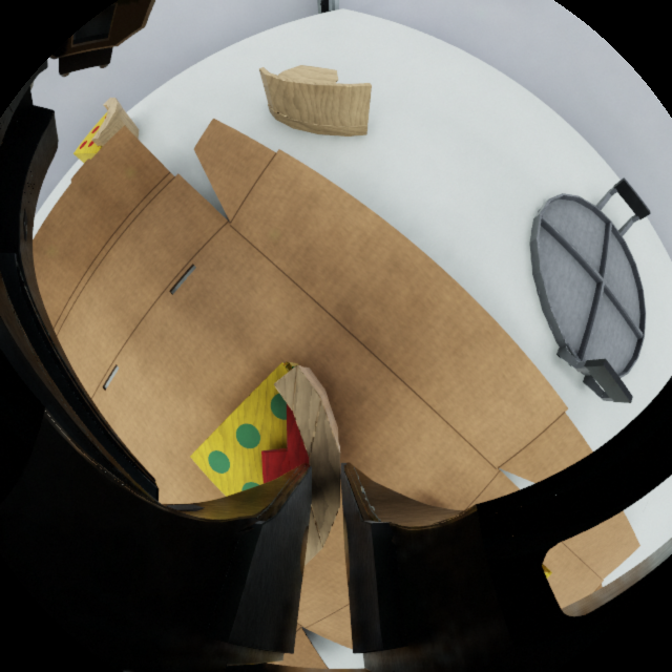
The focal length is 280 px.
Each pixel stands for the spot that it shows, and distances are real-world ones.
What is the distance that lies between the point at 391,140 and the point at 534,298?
0.538ft

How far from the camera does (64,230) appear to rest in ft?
0.398

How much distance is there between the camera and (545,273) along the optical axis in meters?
0.160

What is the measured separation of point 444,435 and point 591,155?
1.263ft

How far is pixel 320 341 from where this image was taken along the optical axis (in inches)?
6.17

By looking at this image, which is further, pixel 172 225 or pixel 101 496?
pixel 172 225

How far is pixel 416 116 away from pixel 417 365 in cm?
21.7

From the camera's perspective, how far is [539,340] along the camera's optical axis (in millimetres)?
157

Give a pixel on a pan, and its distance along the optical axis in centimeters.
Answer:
[574, 229], 16.6 centimeters

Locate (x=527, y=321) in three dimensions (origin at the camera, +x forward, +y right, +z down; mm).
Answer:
(159, 133, -10)

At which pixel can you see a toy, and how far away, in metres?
(301,395), 0.103 metres

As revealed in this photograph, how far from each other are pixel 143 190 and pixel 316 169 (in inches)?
5.12

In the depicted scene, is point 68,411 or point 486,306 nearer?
point 68,411

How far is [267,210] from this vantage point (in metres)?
0.157

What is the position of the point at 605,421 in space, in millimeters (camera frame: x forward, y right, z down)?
(147, 231, 73)

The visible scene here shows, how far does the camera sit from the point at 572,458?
0.115 metres

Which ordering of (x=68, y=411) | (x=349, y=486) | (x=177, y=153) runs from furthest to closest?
(x=177, y=153), (x=349, y=486), (x=68, y=411)

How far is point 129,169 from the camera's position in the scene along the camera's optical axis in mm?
133

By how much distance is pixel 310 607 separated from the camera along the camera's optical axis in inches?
5.20
